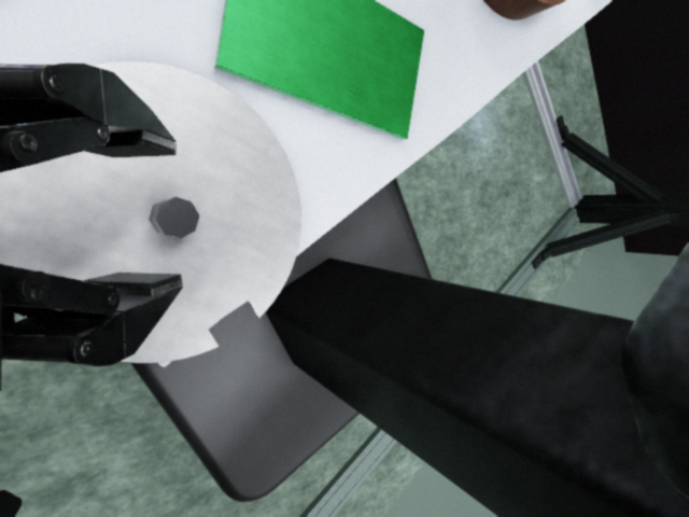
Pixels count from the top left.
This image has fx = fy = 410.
Given point x=362, y=274 and the green board seen at x=350, y=63, return the one closer to the camera. Tell me briefly.
The green board seen at x=350, y=63 is the nearer one.

Which is nearer to the camera, would you say: point x=466, y=78 or point x=166, y=252? Tell me briefly.
It looks like point x=166, y=252 is nearer.

Need depth of point x=296, y=226 from the camera. Measure in inches. Tell me briefly.
Close to 10.9 inches.

quick q: point x=343, y=49 under 5 inches from the cam? (yes/no)
No

Depth to point x=32, y=2, please. Measure in inches. Tell me briefly.
7.9 inches from the camera.

How far away does point x=674, y=339 sit from the point where this was shot (inches)? Tell me briefly.
Depth: 6.2 inches.

